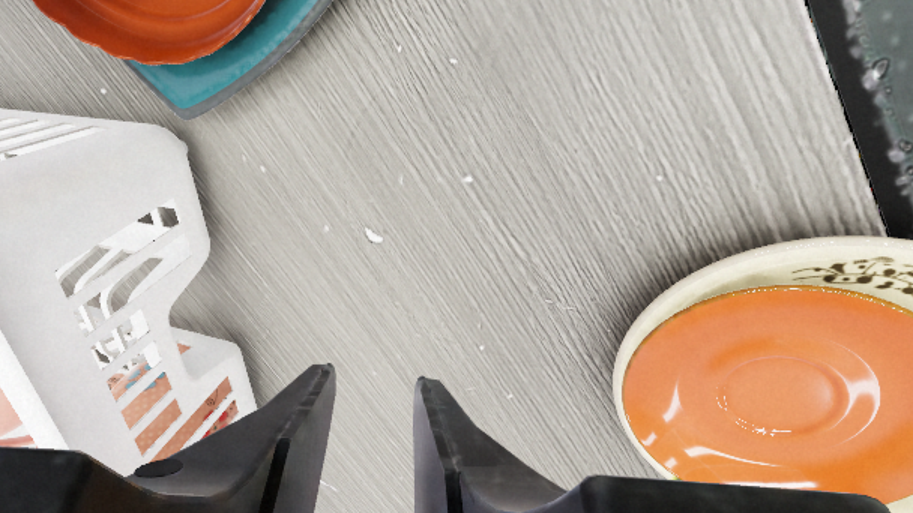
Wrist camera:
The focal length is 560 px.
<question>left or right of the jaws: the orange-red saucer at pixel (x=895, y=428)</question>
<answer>right</answer>
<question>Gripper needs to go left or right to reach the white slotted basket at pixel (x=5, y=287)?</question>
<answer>left</answer>
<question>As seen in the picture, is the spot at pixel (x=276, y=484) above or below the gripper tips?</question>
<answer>below</answer>
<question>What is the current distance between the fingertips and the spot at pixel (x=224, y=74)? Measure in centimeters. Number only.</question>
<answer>17.0</answer>
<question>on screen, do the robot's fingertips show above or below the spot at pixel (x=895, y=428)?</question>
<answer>above</answer>
